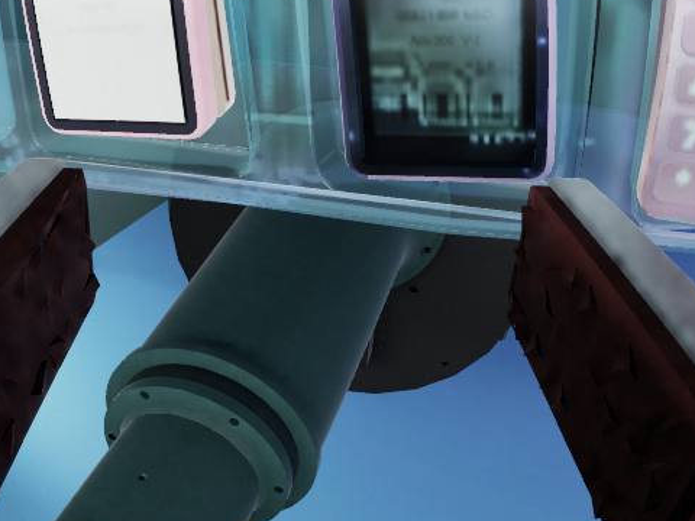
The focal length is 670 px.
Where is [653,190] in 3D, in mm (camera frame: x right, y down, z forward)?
(79, -16, 159)

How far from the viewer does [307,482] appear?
440 mm

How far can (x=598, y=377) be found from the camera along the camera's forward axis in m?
0.052

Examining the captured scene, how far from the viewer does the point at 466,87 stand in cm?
15.5

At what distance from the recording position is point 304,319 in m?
0.471

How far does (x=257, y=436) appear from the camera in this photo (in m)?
0.394

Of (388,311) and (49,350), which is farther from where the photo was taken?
(388,311)

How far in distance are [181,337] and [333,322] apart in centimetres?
12.1

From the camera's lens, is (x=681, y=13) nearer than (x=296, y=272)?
Yes

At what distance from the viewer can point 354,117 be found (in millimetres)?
160

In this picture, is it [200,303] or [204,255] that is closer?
[200,303]

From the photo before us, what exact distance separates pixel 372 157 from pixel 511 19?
0.050 m

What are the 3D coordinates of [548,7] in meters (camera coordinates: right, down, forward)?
(0.046, -0.055, 0.137)

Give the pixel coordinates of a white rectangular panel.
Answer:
(91, 47)

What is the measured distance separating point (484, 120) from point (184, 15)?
0.252 ft

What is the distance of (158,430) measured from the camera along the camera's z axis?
0.382 m

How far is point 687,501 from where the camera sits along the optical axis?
39mm

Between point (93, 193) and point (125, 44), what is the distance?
633 millimetres
